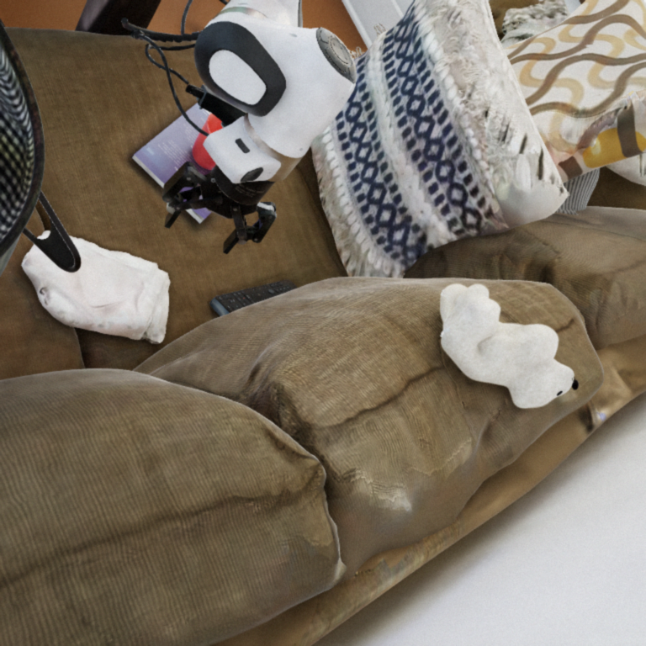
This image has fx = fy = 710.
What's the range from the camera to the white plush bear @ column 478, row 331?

The camera is 77.9cm from the white plush bear @ column 478, row 331.

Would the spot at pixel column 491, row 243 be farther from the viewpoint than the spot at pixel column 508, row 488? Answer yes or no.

yes

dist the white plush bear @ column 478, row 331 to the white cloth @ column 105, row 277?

They're about 55.5cm apart.

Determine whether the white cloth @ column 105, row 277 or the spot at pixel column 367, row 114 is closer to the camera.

The white cloth @ column 105, row 277 is nearer the lens.

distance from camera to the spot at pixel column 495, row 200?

Depth: 113.2cm.

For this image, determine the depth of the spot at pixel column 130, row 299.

The spot at pixel column 130, row 299 sits about 102.4cm away.

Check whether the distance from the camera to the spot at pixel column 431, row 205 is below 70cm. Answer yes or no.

no

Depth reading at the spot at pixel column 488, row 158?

That's 111.2cm.

